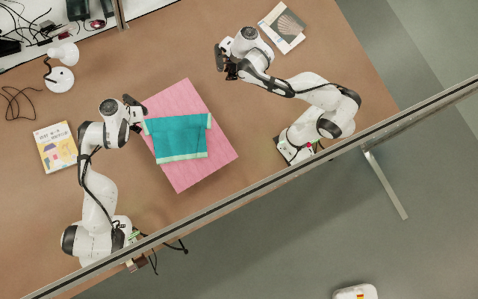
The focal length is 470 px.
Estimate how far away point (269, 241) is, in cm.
311.5
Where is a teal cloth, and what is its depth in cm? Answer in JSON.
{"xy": [191, 134], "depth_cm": 234.5}
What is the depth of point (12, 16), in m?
2.460
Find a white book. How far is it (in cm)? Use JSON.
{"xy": [265, 28], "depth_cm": 264.7}
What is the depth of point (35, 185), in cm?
228.8
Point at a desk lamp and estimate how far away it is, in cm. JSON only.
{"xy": [68, 54], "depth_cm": 215.5}
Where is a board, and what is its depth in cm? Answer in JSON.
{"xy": [216, 155], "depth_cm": 235.5}
